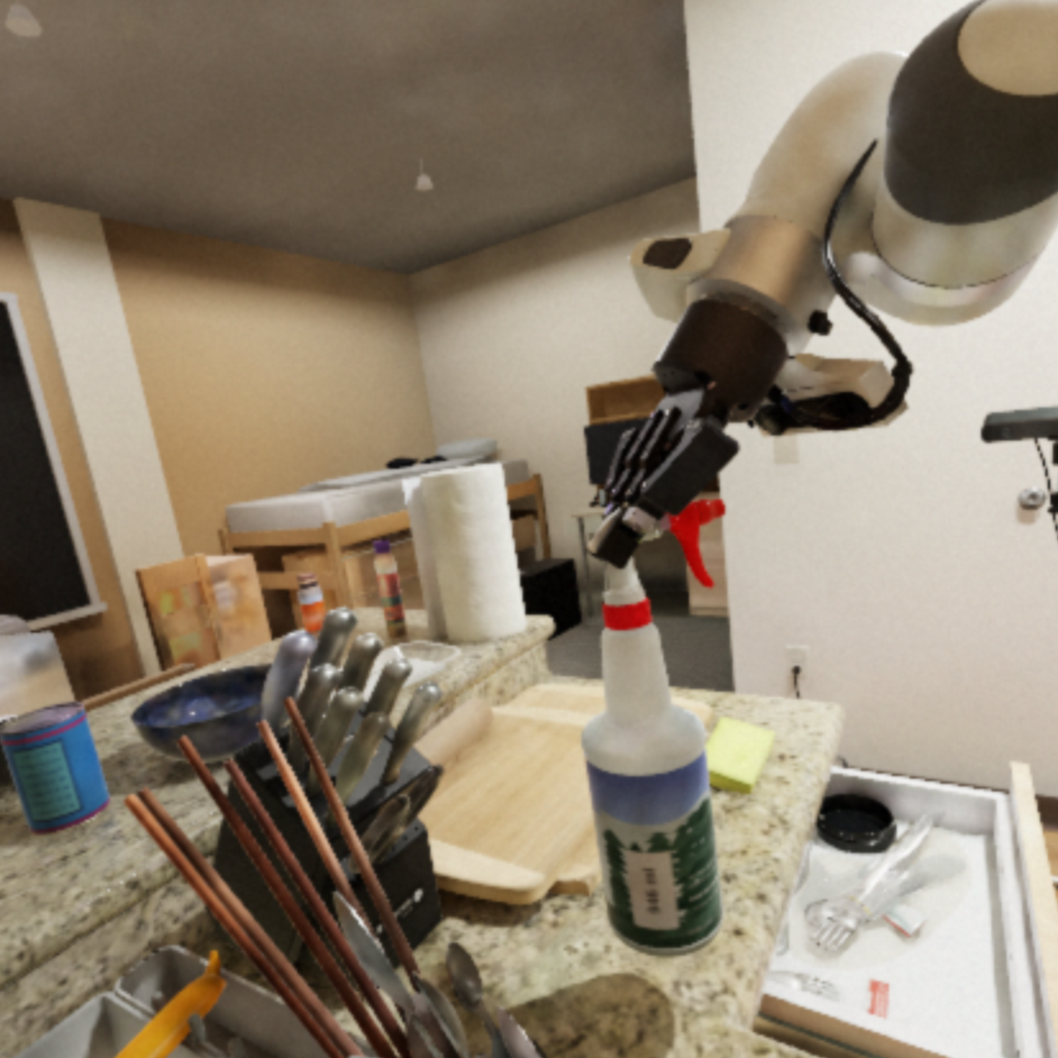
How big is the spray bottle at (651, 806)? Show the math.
True span ≈ 22.8 cm
Endpoints: (631, 630), (669, 958)
Apparent span = √((669 − 631)² + (958 − 630)²) = 330 px
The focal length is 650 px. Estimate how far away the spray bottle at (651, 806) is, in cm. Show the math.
Depth = focal length × true span / apparent span = 650 × 22.8 / 330 = 44.9 cm
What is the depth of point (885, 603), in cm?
192.0
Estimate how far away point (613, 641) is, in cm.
43.2
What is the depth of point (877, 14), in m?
1.605
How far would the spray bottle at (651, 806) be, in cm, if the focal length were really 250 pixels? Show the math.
Depth = focal length × true span / apparent span = 250 × 22.8 / 330 = 17.3 cm
